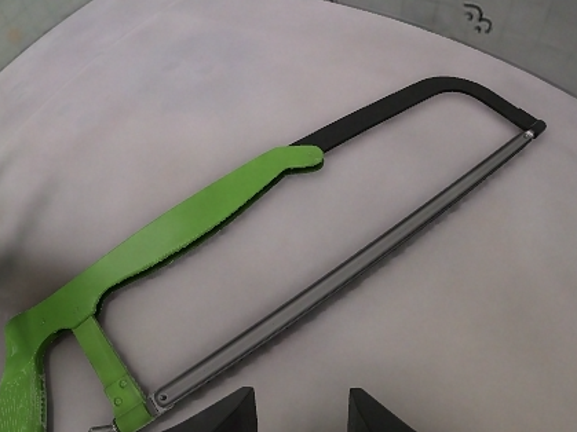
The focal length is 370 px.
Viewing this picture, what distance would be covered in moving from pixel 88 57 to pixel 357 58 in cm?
29.3

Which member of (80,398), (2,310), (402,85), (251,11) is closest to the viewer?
(80,398)

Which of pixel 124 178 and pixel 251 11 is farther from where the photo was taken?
pixel 251 11

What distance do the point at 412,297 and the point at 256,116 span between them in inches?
6.69

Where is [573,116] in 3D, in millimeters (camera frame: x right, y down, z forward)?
(256, -96, 259)

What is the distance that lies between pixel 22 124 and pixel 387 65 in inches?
14.08

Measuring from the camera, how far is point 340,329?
0.604 feet

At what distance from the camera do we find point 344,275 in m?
0.187

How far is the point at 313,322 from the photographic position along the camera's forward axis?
187 millimetres

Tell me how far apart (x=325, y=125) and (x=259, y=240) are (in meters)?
0.100

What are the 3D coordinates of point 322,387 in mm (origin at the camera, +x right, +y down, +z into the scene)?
(16, 84, 169)

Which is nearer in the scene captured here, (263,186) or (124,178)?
(263,186)

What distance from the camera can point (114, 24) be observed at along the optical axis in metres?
0.391

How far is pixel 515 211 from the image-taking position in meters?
0.212

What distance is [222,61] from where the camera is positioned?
1.031ft

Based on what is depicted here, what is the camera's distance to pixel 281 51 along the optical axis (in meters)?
0.315

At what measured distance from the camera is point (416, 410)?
158 mm
